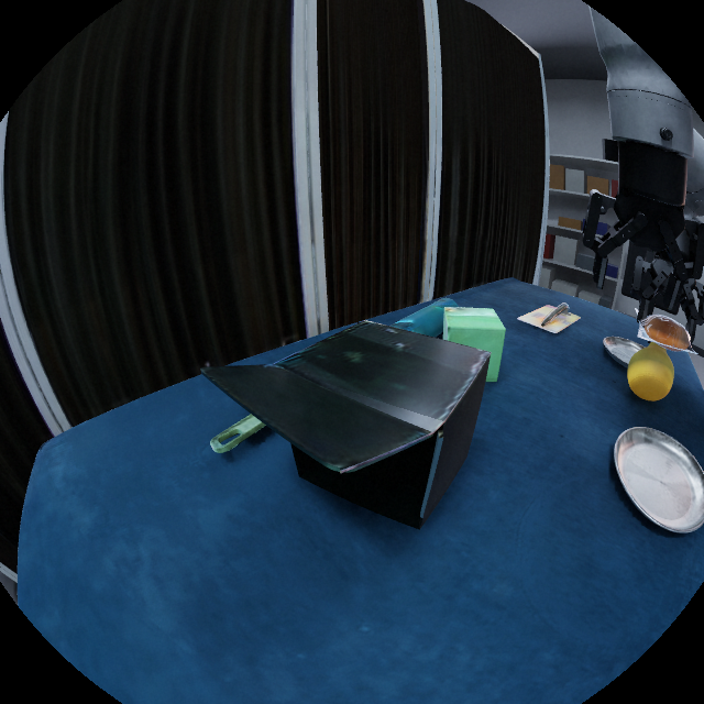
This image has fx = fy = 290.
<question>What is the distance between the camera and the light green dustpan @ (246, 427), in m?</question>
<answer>0.235 metres</answer>
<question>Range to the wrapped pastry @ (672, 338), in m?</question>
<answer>0.193 metres</answer>
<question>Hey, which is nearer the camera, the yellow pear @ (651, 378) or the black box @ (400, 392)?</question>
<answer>the black box</answer>
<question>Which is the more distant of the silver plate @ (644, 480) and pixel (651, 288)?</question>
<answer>pixel (651, 288)</answer>
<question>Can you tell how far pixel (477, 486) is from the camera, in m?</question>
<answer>0.194 metres</answer>
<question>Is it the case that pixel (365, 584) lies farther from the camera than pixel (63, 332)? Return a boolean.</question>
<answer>false</answer>
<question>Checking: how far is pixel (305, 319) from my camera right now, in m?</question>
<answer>0.525 metres</answer>
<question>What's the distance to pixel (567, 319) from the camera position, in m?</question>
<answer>0.496 metres</answer>
